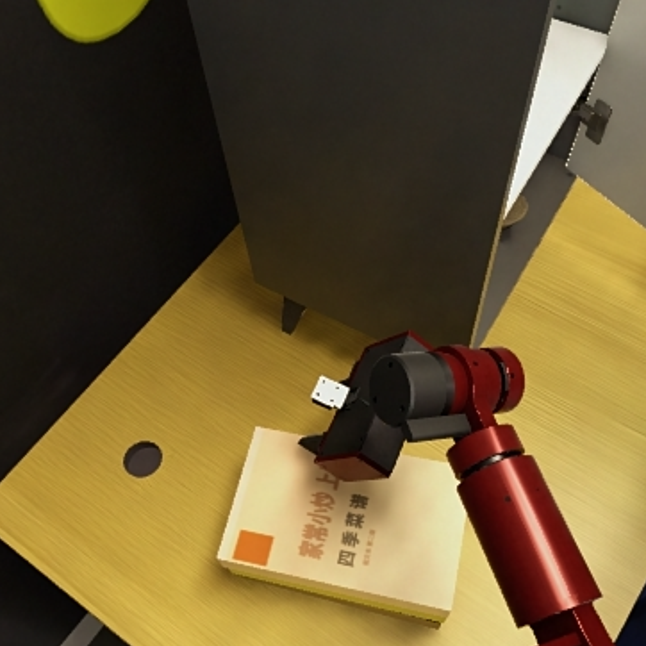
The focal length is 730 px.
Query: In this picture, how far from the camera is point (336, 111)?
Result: 66.4cm.
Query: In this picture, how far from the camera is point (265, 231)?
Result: 88.5cm.
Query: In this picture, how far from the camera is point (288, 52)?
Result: 64.1cm.
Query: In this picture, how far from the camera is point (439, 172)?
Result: 65.2cm.
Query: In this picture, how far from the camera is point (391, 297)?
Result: 84.7cm.
